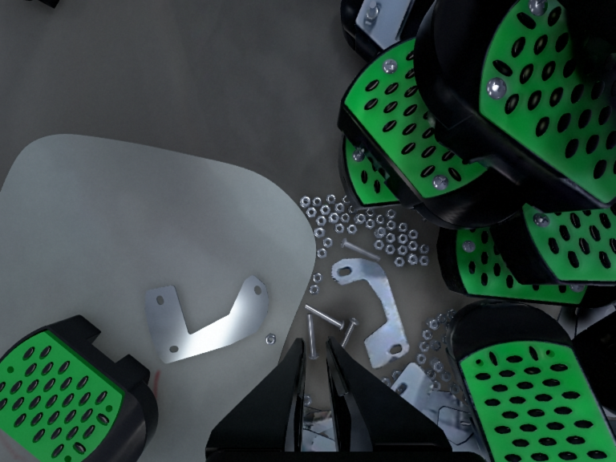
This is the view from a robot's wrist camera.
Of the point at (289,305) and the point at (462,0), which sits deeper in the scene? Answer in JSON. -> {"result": "point at (289,305)"}
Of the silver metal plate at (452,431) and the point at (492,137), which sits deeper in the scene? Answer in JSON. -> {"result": "silver metal plate at (452,431)"}
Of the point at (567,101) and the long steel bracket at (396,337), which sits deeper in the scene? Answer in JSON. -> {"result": "long steel bracket at (396,337)"}
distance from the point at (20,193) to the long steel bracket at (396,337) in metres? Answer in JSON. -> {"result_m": 0.298}
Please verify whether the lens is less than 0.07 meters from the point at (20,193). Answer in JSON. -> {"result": false}
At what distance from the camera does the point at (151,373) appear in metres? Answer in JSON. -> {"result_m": 0.147}
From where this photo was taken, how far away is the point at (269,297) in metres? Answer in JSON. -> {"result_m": 0.150}
